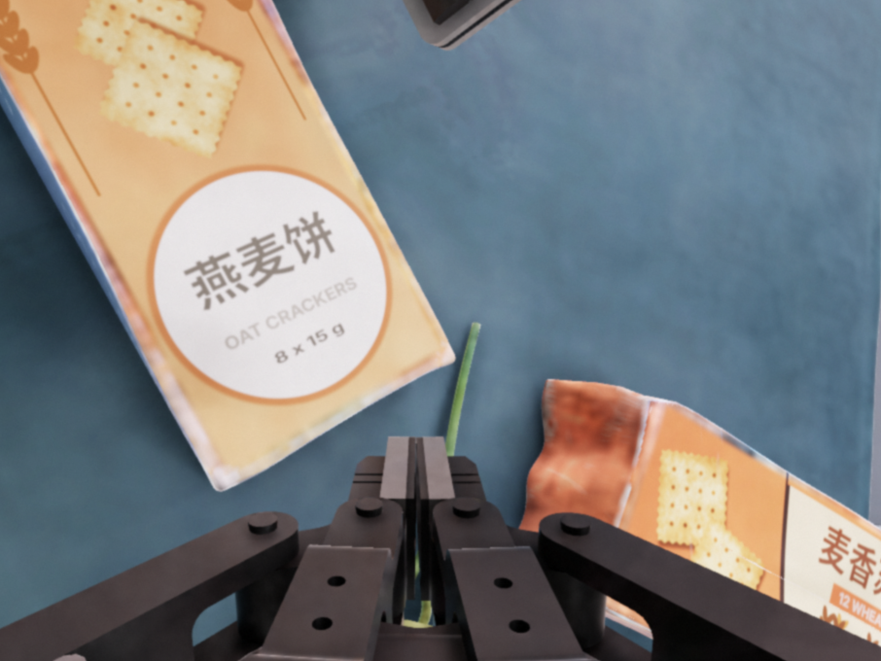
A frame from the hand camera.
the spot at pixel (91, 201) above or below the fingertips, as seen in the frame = above
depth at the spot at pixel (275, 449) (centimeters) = 20.8
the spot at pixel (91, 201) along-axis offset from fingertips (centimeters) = 5.8
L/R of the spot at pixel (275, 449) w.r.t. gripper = left
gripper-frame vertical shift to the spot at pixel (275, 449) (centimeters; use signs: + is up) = -1.1
